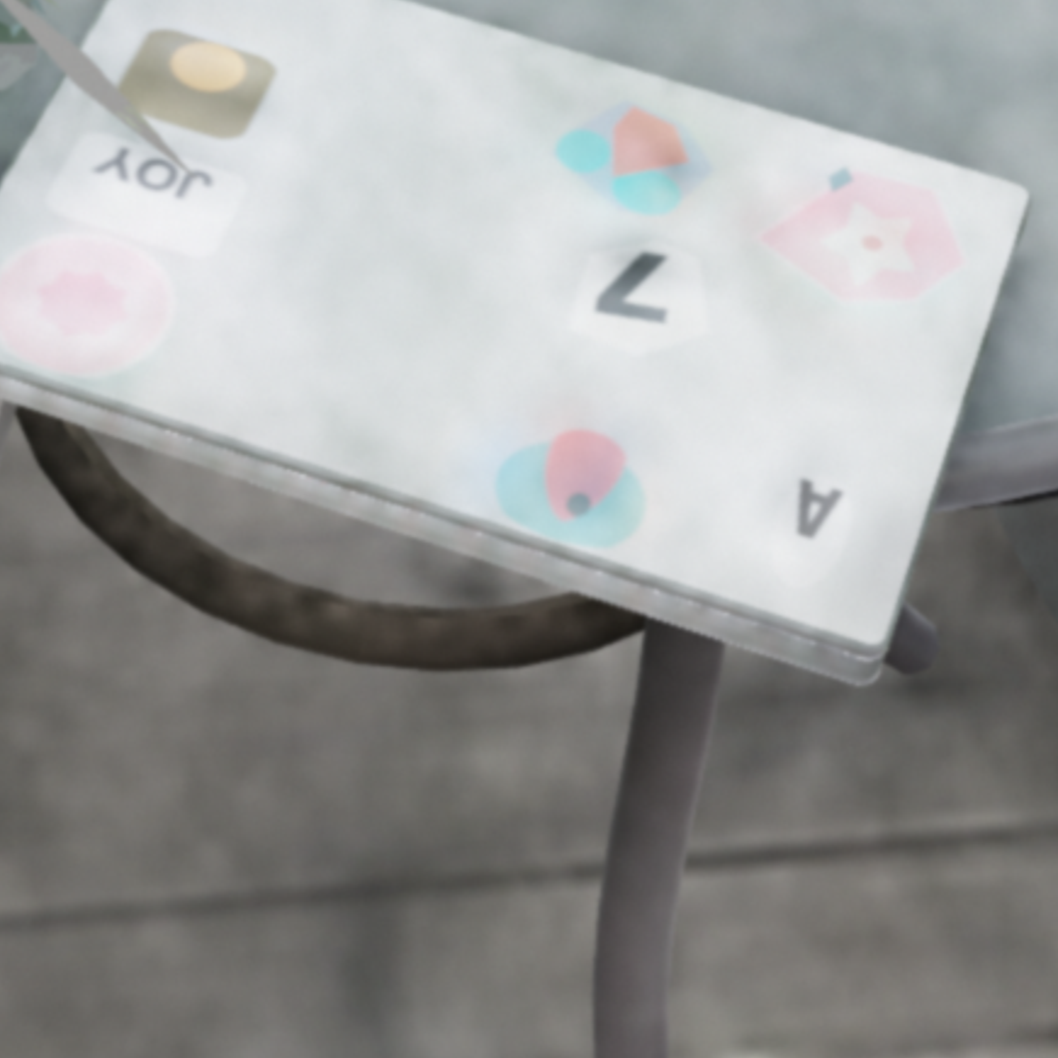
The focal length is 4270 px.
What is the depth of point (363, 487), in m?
1.316
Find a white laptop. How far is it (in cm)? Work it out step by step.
Location: (385, 254)
Edges: (29, 132), (955, 440)
Apparent span = sqrt((955 - 29)**2 + (440 - 132)**2) = 976 px
Real span ~ 31.6 cm
Distance = focal length * real span / apparent span = 4270 * 31.6 / 976 = 138.2 cm
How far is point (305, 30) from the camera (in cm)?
146.1
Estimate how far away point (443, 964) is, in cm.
213.2
